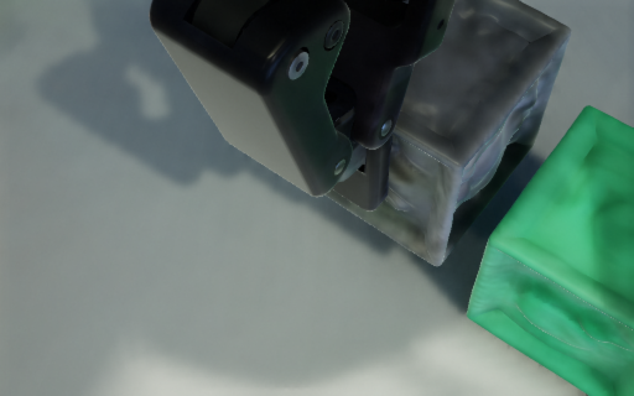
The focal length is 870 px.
Depth estimate for point column 494, row 78, please. Answer: 22.0 centimetres.
Give me the direct distance from point column 66, row 385 to point column 411, row 272. Answer: 11.2 centimetres.
Say whether point column 66, row 385 sits closer to the lens than point column 52, row 161 does. Answer: Yes.
Along the viewing direction, how far away is point column 66, row 303? Answer: 27.7 centimetres.
What's the camera depth reading for point column 197, row 284? Answer: 27.9 centimetres.
What is the depth value of point column 565, row 104? Answer: 31.0 centimetres.
Can you tell how far point column 411, row 272 is from the camera? Answer: 27.9 centimetres.
